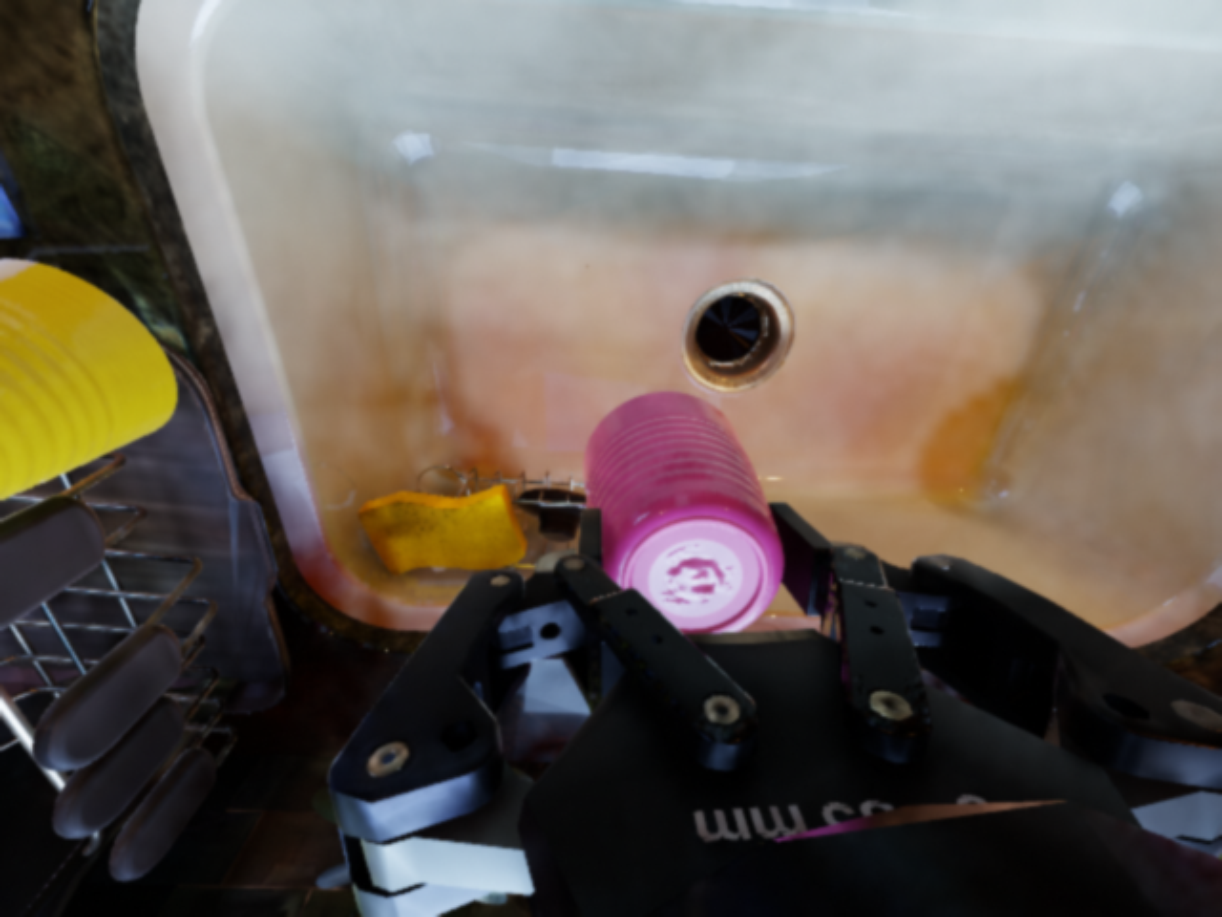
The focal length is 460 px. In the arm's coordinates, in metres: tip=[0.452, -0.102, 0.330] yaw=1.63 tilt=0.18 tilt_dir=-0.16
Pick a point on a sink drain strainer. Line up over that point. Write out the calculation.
Sink drain strainer: at (722, 333)
Spot straight below the gripper: (634, 333)
Offset right in the picture ≈ 0.103 m
Offset up in the picture ≈ -0.012 m
Picture right, in the arm's axes = (cos(yaw), sin(yaw)) = (cos(1.63), sin(1.63)) = (-0.059, 0.998)
Picture up, in the arm's axes = (-sin(yaw), cos(yaw)) = (-0.998, -0.059)
Move = offset right · picture right + offset up · picture up = 0.103 · (-0.059, 0.998) + (-0.012) · (-0.998, -0.059) = (0.006, 0.104) m
Target = tip + move = (0.452, -0.102) + (0.006, 0.104) = (0.458, 0.002) m
Length of the move = √(0.006² + 0.104²) = 0.104 m
Lined up before moving (within 0.02 m)? 0.104 ≥ 0.02, so no
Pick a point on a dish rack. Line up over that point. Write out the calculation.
Dish rack: at (172, 547)
Spot straight below the gripper: (634, 333)
Offset right in the picture ≈ -0.309 m
Offset up in the picture ≈ -0.083 m
Picture right, in the arm's axes = (cos(yaw), sin(yaw)) = (cos(1.63), sin(1.63)) = (-0.059, 0.998)
Picture up, in the arm's axes = (-sin(yaw), cos(yaw)) = (-0.998, -0.059)
Move = offset right · picture right + offset up · picture up = -0.309 · (-0.059, 0.998) + (-0.083) · (-0.998, -0.059) = (0.101, -0.303) m
Target = tip + move = (0.452, -0.102) + (0.101, -0.303) = (0.553, -0.405) m
Length of the move = √(0.101² + (-0.303)²) = 0.319 m
Lined up before moving (within 0.02 m)? 0.319 ≥ 0.02, so no
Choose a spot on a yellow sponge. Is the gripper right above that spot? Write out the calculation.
Yellow sponge: at (451, 522)
Spot straight below the gripper: (634, 333)
Offset right in the picture ≈ -0.152 m
Offset up in the picture ≈ -0.109 m
Picture right, in the arm's axes = (cos(yaw), sin(yaw)) = (cos(1.63), sin(1.63)) = (-0.059, 0.998)
Picture up, in the arm's axes = (-sin(yaw), cos(yaw)) = (-0.998, -0.059)
Move = offset right · picture right + offset up · picture up = -0.152 · (-0.059, 0.998) + (-0.109) · (-0.998, -0.059) = (0.118, -0.145) m
Target = tip + move = (0.452, -0.102) + (0.118, -0.145) = (0.570, -0.247) m
Length of the move = √(0.118² + (-0.145)²) = 0.187 m
Lined up (within 0.02 m)? 0.187 ≥ 0.02, so no
